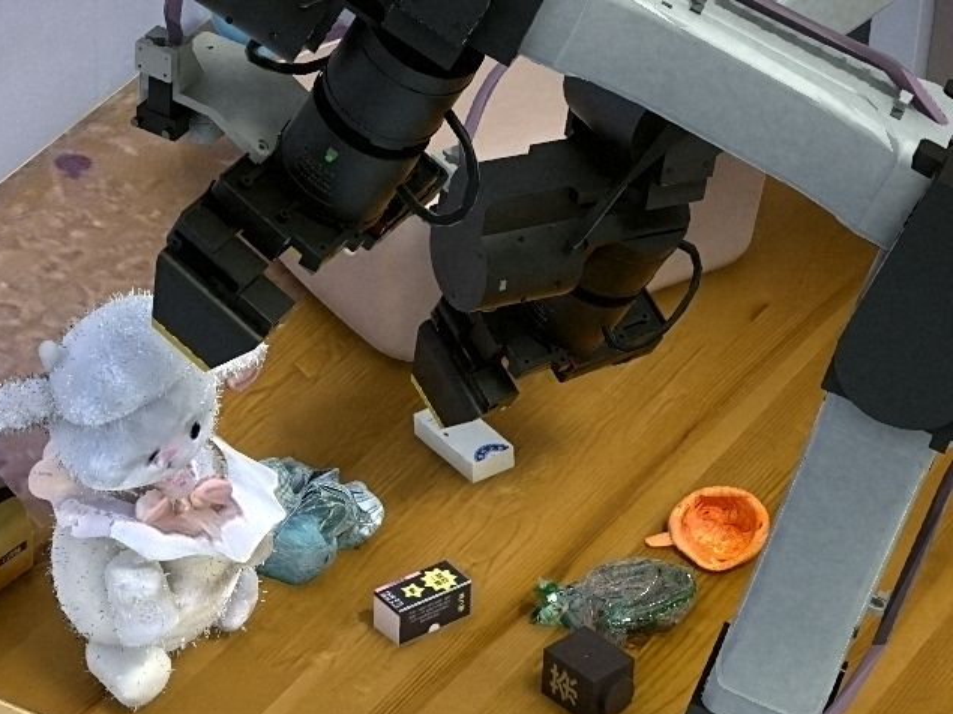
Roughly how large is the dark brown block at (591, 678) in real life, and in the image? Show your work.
Real size ~ 5.2 cm
Opposite edges: (546, 648), (629, 703)
Apparent size = sqrt((629 - 546)**2 + (703 - 648)**2) = 100 px
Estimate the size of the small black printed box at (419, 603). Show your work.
Real size ~ 5.7 cm
Opposite edges: (374, 623), (472, 581)
Apparent size = sqrt((472 - 374)**2 + (623 - 581)**2) = 107 px
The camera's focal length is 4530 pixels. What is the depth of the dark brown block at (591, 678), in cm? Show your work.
Distance = focal length * real size / apparent size = 4530 * 5.2 / 100 = 235.6 cm
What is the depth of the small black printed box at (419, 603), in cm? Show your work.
Distance = focal length * real size / apparent size = 4530 * 5.7 / 107 = 241.3 cm
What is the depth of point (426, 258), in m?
2.545
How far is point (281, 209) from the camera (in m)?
2.016
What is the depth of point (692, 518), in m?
2.482
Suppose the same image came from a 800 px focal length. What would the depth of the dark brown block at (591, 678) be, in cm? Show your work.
Distance = focal length * real size / apparent size = 800 * 5.2 / 100 = 41.6 cm
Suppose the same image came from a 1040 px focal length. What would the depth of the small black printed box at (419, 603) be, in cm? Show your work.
Distance = focal length * real size / apparent size = 1040 * 5.7 / 107 = 55.4 cm
